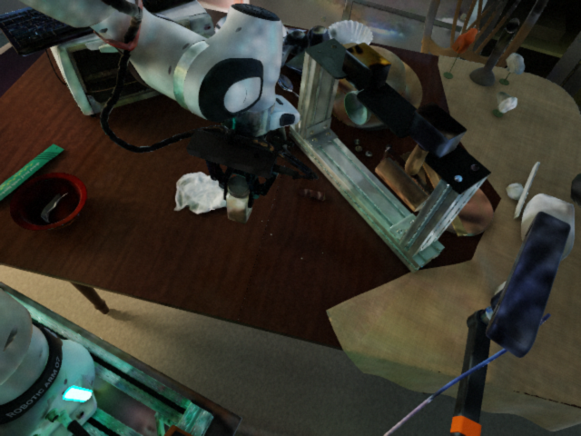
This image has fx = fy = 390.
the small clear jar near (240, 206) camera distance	75.7 cm
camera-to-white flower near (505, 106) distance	107.9 cm
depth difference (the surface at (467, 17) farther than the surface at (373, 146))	53.5 cm
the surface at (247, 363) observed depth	143.5 cm
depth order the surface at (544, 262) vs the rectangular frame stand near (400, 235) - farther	the rectangular frame stand near (400, 235)
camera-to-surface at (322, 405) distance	137.8 cm
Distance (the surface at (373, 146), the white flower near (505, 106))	39.8 cm
